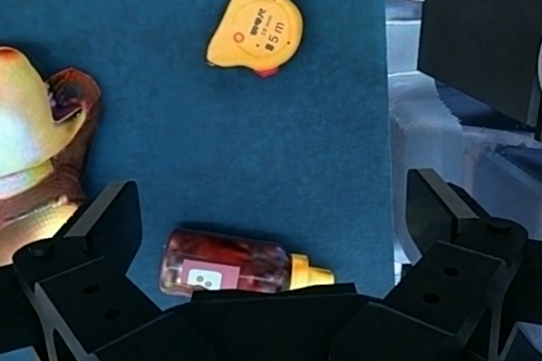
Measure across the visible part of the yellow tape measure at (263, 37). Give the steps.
Real span ~ 6.5 cm
Endpoints: (223, 18), (293, 52)
Span in pixels = sqrt((293 - 223)**2 + (52 - 18)**2) = 78 px
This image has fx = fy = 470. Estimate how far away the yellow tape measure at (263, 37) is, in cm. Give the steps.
Depth = focal length * real span / span in pixels = 470 * 6.5 / 78 = 39.2 cm
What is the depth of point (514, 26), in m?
0.483
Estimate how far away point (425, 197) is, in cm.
13.1
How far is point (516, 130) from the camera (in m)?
0.588
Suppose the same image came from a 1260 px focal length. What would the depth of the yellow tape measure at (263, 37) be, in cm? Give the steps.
Depth = focal length * real span / span in pixels = 1260 * 6.5 / 78 = 105.0 cm
